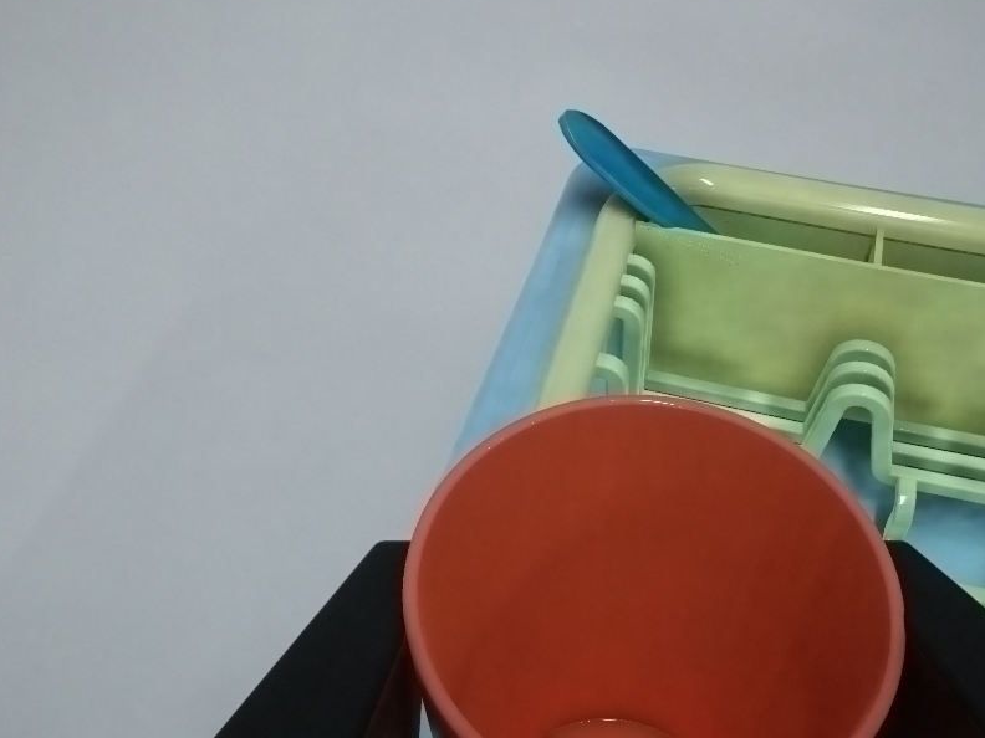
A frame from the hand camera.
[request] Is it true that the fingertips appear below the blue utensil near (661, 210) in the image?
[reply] Yes.
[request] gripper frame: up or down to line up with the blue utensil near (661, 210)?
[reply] You'd move down.
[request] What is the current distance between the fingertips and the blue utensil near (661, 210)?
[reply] Close to 200 millimeters.
